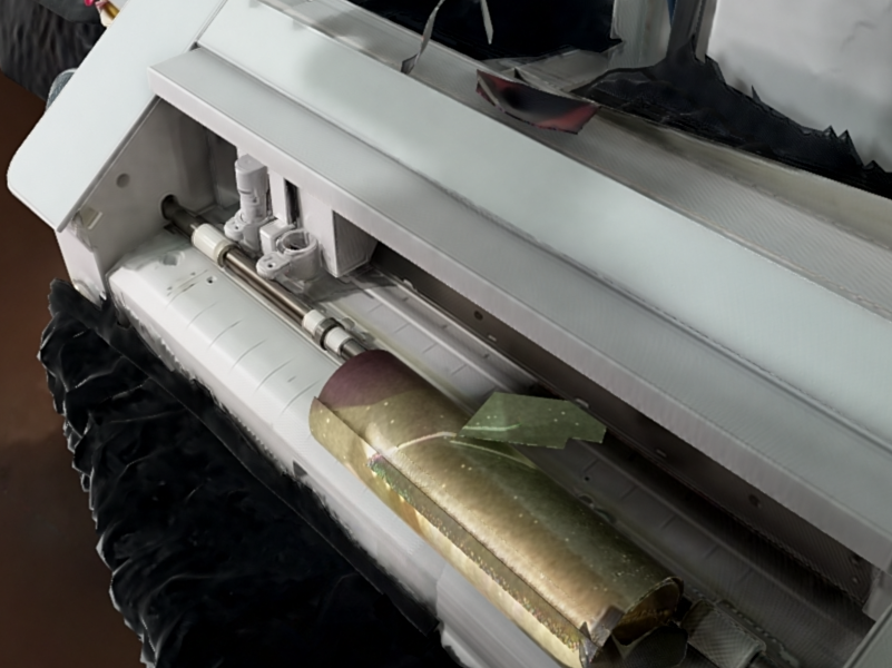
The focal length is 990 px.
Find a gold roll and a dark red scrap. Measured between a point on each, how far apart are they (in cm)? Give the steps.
Gold roll: at (592, 627), depth ≈ 32.4 cm
Dark red scrap: at (509, 98), depth ≈ 44.3 cm
Difference in the image plane ≈ 20.4 cm
Depth difference = 44.3 - 32.4 = 11.9 cm
Straight-line distance = √(difference in the image plane² + depth difference²) = √(20.4² + 11.9²) = 23.6 cm
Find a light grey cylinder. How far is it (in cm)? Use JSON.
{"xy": [255, 174], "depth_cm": 51.2}
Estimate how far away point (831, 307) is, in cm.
32.3
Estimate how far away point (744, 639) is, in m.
0.343
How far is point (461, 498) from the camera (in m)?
0.364
